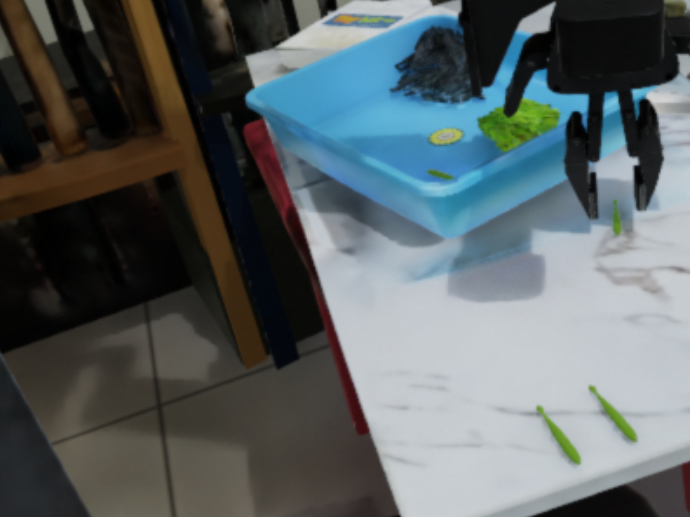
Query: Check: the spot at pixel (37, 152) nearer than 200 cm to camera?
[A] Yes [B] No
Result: A
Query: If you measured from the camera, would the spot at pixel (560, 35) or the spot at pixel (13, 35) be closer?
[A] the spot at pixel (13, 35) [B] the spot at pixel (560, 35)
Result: B
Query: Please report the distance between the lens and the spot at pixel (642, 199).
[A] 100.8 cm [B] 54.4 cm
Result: B
